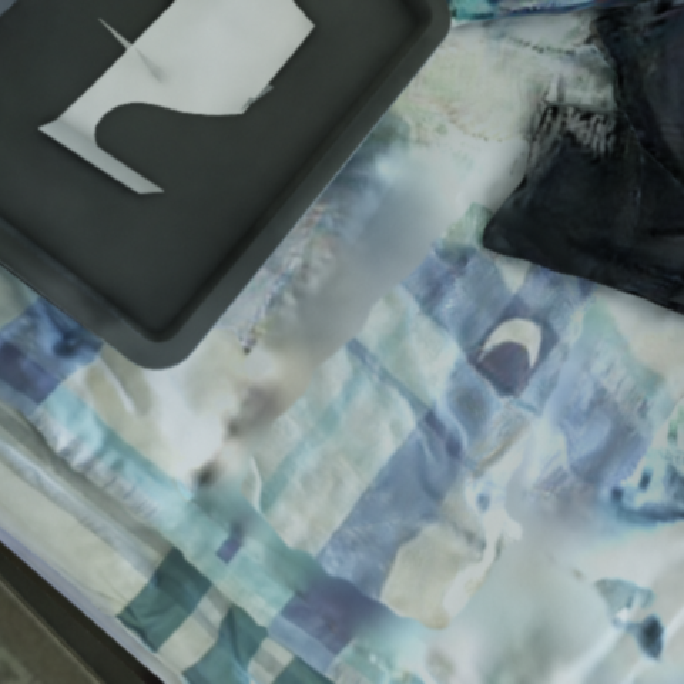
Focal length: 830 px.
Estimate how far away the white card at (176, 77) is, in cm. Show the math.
True size ≈ 6.9 cm
Edges: (139, 37), (212, 115)
Apparent size = √((212 − 139)² + (115 − 37)²) = 107 px
Distance from the camera = focal length × true size ÷ apparent size = 830 × 6.9 ÷ 107 = 53.5 cm
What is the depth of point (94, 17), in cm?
55.5
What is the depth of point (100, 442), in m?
0.610
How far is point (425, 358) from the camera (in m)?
0.713
